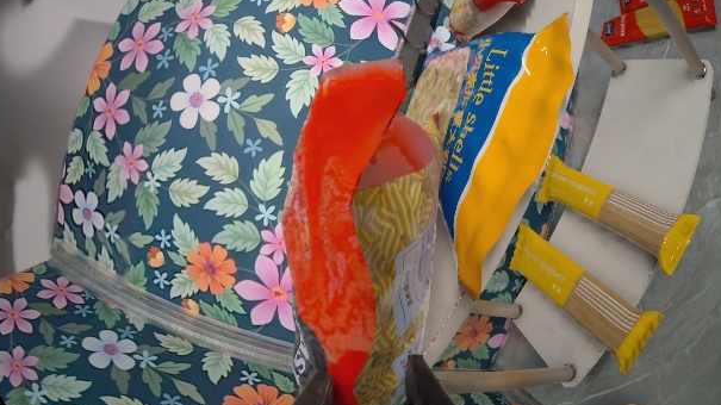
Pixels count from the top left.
left or right from the gripper to the yellow spaghetti bag at (594, 297): right
sensor-to-yellow spaghetti bag at (594, 297) distance: 28.5 cm
